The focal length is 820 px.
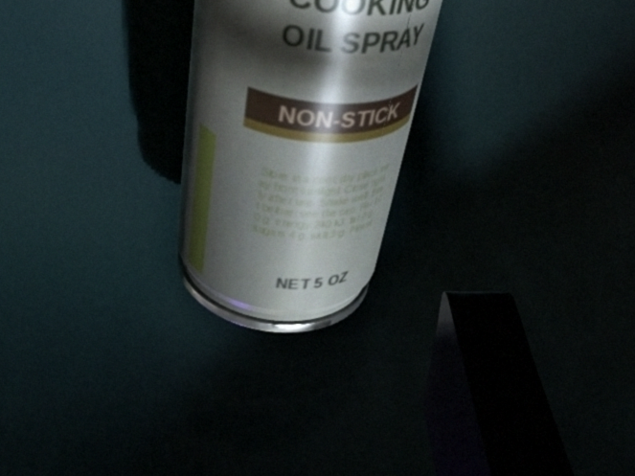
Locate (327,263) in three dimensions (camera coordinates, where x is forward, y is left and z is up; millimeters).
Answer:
(191, -2, -6)

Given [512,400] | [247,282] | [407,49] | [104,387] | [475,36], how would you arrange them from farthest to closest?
[475,36]
[104,387]
[247,282]
[407,49]
[512,400]

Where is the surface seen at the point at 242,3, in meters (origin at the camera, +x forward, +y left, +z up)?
(0.156, 0.014, 0.045)

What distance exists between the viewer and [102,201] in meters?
0.229

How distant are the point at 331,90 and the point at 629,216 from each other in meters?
0.101

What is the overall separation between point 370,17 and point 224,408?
0.374 feet

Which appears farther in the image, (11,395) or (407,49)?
(11,395)

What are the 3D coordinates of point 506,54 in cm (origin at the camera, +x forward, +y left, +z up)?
(23.6, -5.4, 5.3)

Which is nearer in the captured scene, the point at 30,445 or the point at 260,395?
the point at 30,445

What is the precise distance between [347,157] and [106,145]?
88 millimetres

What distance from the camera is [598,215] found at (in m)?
0.225

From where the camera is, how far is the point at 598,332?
21.5 cm

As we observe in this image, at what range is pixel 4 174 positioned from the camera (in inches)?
8.47

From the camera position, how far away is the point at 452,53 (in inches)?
9.47

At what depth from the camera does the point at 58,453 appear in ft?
0.649

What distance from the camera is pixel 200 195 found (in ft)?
0.616

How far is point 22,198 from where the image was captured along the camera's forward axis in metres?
0.218

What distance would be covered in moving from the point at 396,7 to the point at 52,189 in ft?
0.375

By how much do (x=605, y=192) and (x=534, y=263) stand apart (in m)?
0.027

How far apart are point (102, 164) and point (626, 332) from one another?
146 mm

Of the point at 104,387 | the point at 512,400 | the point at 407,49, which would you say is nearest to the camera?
the point at 512,400

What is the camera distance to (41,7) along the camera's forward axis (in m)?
0.218
